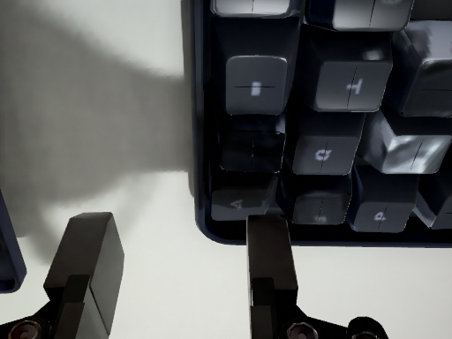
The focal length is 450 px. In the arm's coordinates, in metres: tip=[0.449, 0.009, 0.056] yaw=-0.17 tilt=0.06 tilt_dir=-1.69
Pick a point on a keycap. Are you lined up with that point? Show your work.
Keycap: pixel (261, 79)
Going straight down, the gripper lands at: (189, 154)
Offset right in the image ≈ 0.016 m
Offset up in the image ≈ 0.030 m
Image right, in the arm's axes = (cos(yaw), sin(yaw)) = (cos(-0.17), sin(-0.17)) = (0.986, -0.169)
Image up, in the arm's axes = (-sin(yaw), cos(yaw)) = (0.169, 0.986)
Move = offset right × image right + offset up × image up = 0.016 × (0.986, -0.169) + 0.030 × (0.169, 0.986) = (0.021, 0.027) m
Goal = tip + move = (0.449, 0.009) + (0.021, 0.027) = (0.470, 0.036) m
Length of the move = √(0.021² + 0.027²) = 0.034 m
Lined up (within 0.02 m)? 0.034 ≥ 0.02, so no
